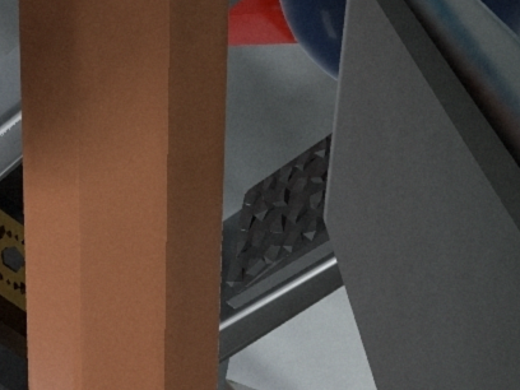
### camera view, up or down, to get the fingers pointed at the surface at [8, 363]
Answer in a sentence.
To line up on the surface at [8, 363], the camera view shows the gripper should go down.

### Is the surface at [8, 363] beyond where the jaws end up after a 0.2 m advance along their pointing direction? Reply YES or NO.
NO.

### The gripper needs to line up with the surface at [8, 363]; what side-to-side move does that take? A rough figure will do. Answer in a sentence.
The left/right displacement of the surface at [8, 363] relative to the tool tip is 0.02 m left.

